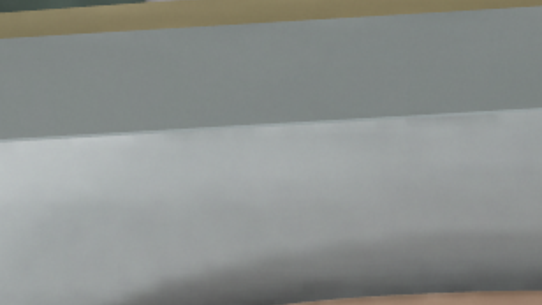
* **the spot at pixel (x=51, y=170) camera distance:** 10.6cm
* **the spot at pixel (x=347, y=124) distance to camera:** 10.4cm
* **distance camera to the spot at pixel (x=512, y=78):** 10.9cm
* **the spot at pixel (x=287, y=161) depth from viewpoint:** 10.6cm
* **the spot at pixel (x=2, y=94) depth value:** 11.2cm
